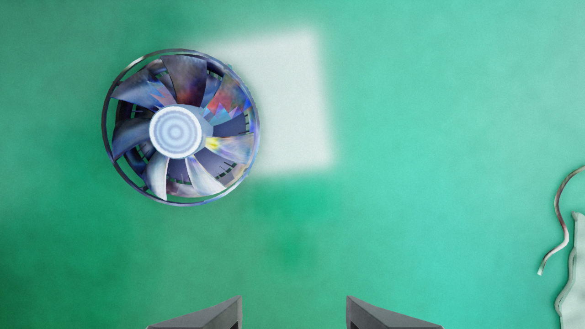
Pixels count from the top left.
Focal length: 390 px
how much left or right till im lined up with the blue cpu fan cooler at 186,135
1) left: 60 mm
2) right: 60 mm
1) left: 60 mm
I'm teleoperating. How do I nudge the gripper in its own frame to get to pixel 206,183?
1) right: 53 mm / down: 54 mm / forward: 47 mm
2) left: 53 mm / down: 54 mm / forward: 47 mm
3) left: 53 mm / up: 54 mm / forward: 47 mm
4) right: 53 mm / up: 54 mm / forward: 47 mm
3) left: 53 mm / up: 54 mm / forward: 47 mm
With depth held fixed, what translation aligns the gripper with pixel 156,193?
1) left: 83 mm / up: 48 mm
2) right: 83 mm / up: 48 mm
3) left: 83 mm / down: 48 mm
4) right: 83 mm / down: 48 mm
1) left: 83 mm / up: 48 mm
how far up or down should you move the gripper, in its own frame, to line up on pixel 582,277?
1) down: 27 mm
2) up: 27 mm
1) down: 27 mm
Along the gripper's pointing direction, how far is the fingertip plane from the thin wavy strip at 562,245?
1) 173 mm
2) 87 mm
2) 87 mm
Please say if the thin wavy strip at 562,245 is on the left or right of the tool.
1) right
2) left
1) right
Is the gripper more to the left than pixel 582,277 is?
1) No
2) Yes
2) Yes
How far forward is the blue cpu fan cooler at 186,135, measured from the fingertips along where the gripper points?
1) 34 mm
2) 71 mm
1) 34 mm
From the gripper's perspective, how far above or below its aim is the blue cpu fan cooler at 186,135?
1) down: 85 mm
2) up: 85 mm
2) up: 85 mm
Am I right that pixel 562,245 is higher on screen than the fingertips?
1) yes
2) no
1) yes
